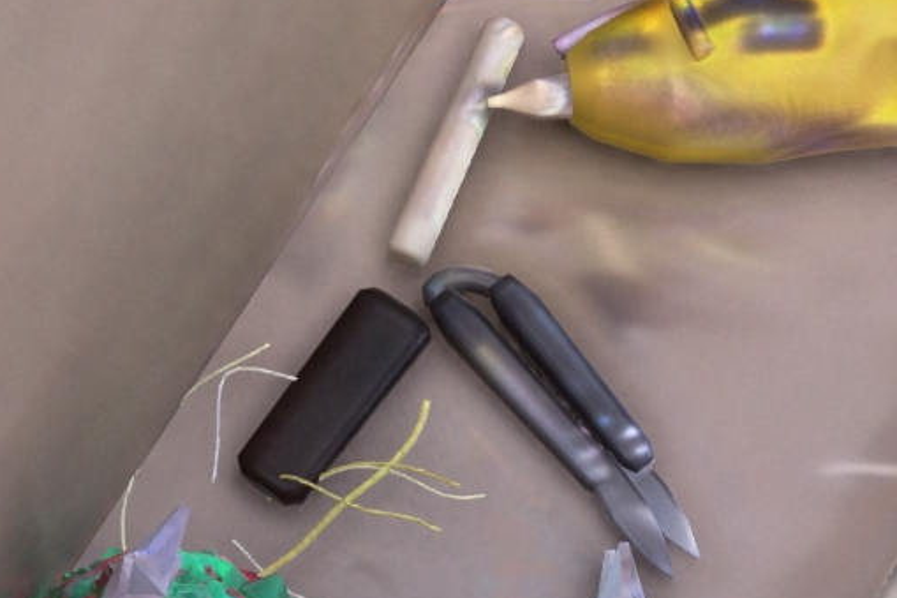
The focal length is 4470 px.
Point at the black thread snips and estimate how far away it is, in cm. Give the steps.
Pixel: (626, 500)
Edges: (445, 268), (694, 540)
Size in the image = √((694 − 445)² + (540 − 268)²) = 369 px
Physical size ≈ 9.4 cm
Distance = focal length × physical size / size in the image = 4470 × 9.4 / 369 = 113.9 cm
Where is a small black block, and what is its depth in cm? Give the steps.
Pixel: (325, 403)
Edges: (262, 493), (403, 304)
Size in the image = √((403 − 262)² + (493 − 304)²) = 236 px
Physical size ≈ 6.1 cm
Distance = focal length × physical size / size in the image = 4470 × 6.1 / 236 = 115.5 cm
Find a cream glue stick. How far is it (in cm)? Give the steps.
Pixel: (460, 140)
Edges: (402, 264), (508, 19)
Size in the image = √((508 − 402)² + (264 − 19)²) = 267 px
Physical size ≈ 7.2 cm
Distance = focal length × physical size / size in the image = 4470 × 7.2 / 267 = 120.5 cm
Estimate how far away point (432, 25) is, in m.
1.180
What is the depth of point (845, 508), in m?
1.129
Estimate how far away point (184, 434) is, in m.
1.142
